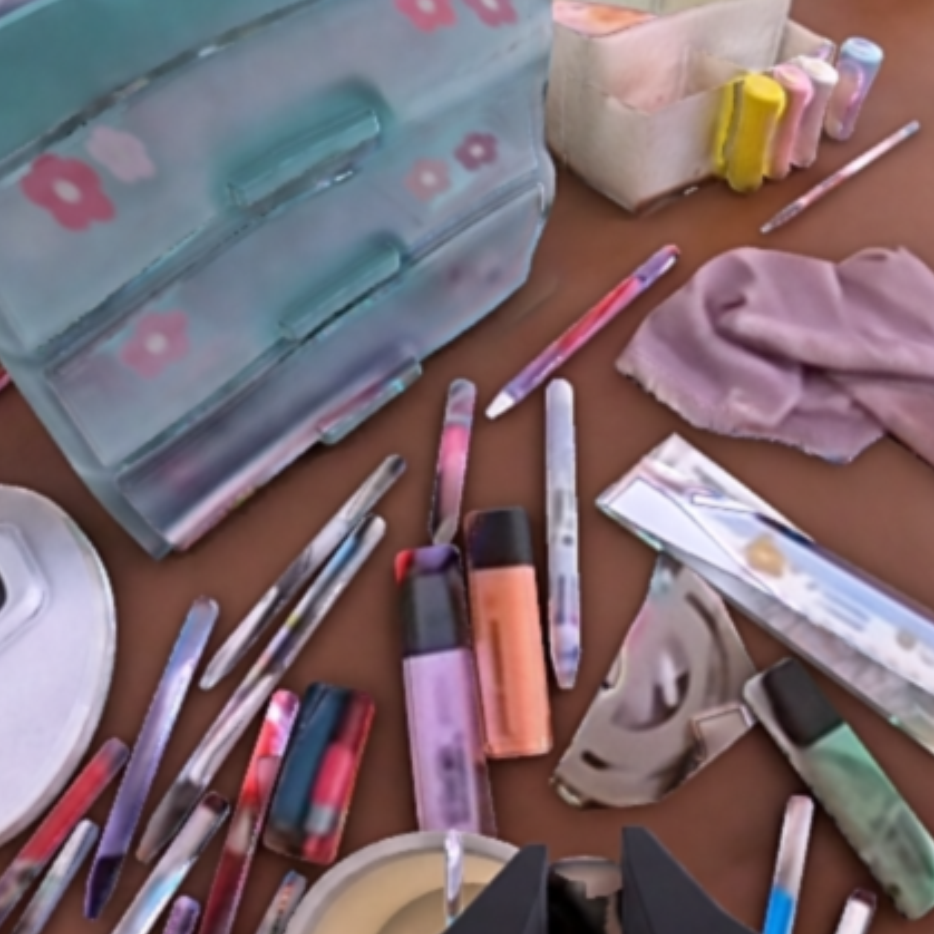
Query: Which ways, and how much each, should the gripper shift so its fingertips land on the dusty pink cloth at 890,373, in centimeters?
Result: 13.7 to the right; 3.6 up; 28.8 forward
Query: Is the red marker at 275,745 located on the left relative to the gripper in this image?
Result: Yes.
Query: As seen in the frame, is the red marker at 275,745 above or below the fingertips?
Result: Above.
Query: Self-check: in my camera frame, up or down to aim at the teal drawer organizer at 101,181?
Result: up
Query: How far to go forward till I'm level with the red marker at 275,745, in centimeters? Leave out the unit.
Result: 16.2
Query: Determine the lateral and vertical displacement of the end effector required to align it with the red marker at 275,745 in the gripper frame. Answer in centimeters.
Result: 11.0 to the left; 8.0 down
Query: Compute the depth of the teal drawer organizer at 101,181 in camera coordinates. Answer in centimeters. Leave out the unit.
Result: 20.8
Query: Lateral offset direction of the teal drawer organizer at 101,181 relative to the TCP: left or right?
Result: left
